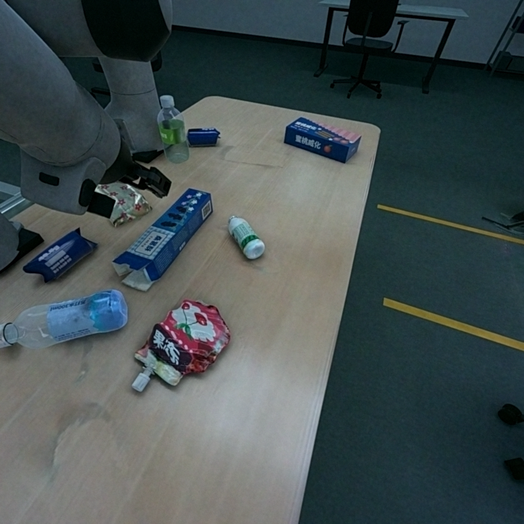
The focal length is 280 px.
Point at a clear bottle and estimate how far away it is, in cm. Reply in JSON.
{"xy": [99, 318], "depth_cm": 38.7}
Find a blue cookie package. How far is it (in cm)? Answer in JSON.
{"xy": [187, 209], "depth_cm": 55.4}
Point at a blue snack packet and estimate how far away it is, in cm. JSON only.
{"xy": [53, 259], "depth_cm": 47.0}
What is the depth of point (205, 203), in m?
0.585
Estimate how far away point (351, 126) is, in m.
0.983
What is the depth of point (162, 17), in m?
0.240
